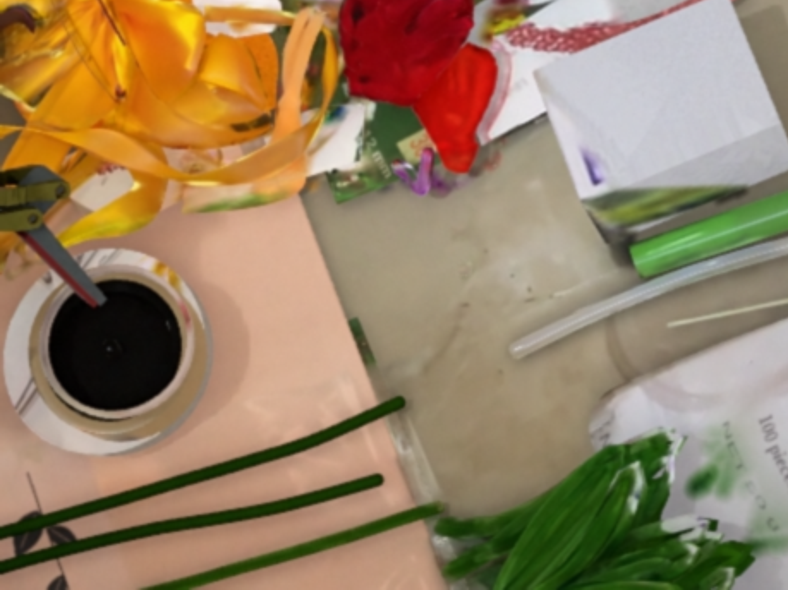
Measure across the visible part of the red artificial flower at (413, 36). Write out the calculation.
Physical span ≈ 7.2 cm
Edge pixels: (338, 10), (458, 52)
Apparent span = √((458 - 338)² + (52 - 10)²) = 127 px
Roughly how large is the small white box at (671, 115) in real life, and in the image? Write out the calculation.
Physical span ≈ 11.2 cm
Edge pixels: (564, 159), (762, 78)
Apparent span = √((762 - 564)² + (159 - 78)²) = 214 px
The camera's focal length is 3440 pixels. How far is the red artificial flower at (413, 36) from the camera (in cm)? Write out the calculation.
Depth = focal length · physical span / apparent span = 3440 · 7.2 / 127 = 195.0 cm
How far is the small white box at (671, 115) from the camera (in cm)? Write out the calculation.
Depth = focal length · physical span / apparent span = 3440 · 11.2 / 214 = 180.0 cm
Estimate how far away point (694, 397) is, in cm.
180.3
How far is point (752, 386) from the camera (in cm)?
179.6
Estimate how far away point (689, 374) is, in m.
1.811
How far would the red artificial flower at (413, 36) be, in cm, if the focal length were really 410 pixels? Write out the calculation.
Depth = focal length · physical span / apparent span = 410 · 7.2 / 127 = 23.2 cm
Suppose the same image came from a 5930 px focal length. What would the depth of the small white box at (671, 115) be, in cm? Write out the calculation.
Depth = focal length · physical span / apparent span = 5930 · 11.2 / 214 = 310.4 cm
